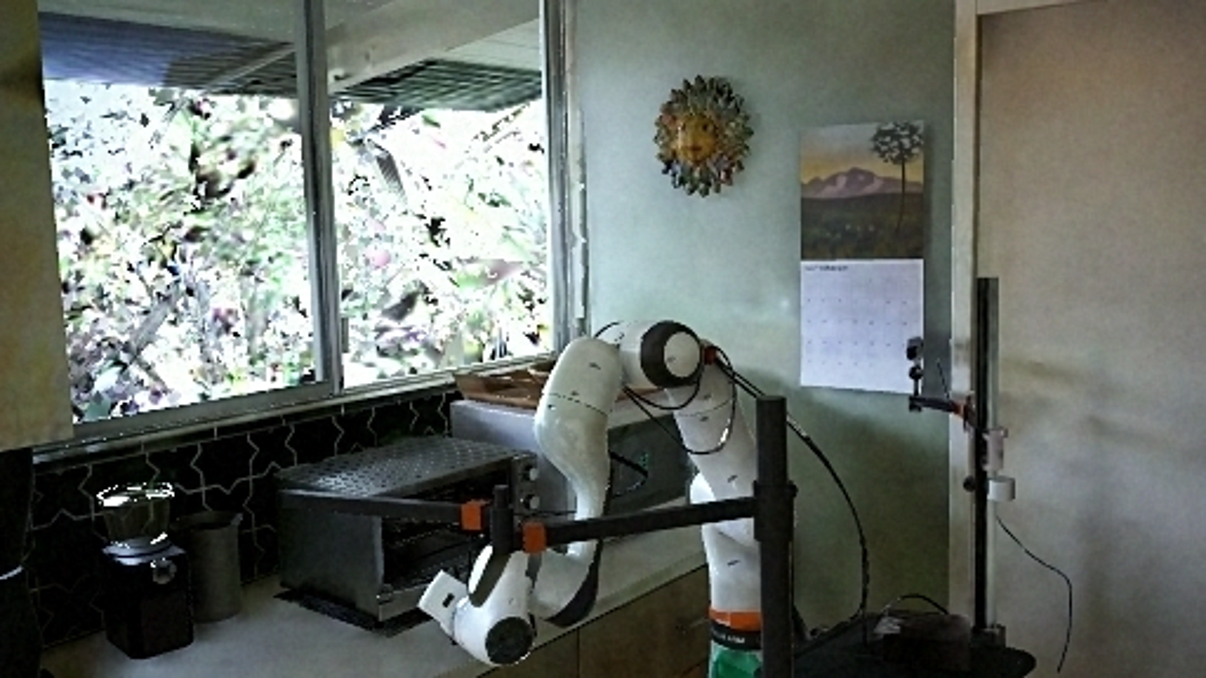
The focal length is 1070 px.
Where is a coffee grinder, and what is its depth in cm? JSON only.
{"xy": [140, 580], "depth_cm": 180.2}
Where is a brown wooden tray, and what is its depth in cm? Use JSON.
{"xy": [505, 387], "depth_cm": 259.6}
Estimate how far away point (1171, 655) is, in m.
2.144
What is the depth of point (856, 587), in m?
2.562
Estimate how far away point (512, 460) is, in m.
2.140
